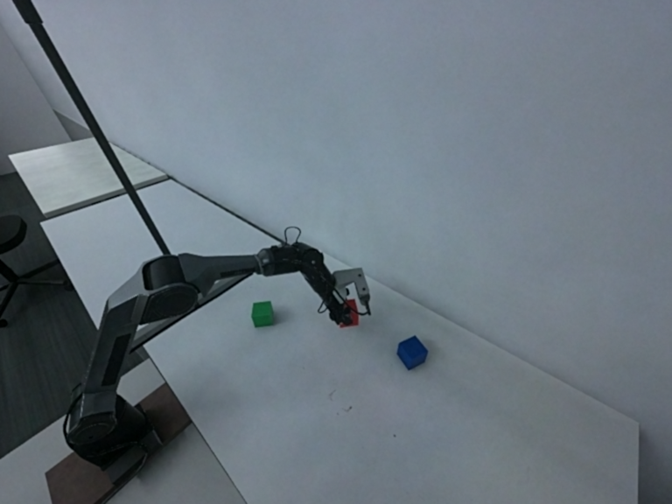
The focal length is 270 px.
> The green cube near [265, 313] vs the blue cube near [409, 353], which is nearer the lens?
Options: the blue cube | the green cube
the blue cube
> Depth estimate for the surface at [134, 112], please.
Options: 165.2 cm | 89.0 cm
165.2 cm
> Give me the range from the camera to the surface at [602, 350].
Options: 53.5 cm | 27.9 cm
53.5 cm
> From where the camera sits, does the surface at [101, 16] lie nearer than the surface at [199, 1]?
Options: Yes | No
No
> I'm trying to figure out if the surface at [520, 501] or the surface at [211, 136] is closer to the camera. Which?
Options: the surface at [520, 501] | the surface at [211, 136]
the surface at [520, 501]
